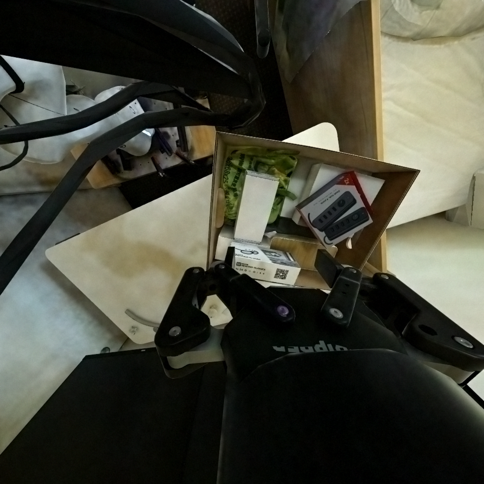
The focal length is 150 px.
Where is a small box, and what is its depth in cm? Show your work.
Location: (253, 211)
Edge pixels: (249, 241), (262, 173)
Size in the image = sqrt((262 - 249)^2 + (241 - 173)^2) = 69 px
True size: about 17.4 cm
Distance from the camera = focal length * true size / size in the image = 150 * 17.4 / 69 = 37.8 cm
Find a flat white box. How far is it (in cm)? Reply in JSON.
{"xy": [324, 172], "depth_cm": 32.9}
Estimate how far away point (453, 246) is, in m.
0.759
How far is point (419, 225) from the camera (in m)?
0.980
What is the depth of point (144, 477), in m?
0.355
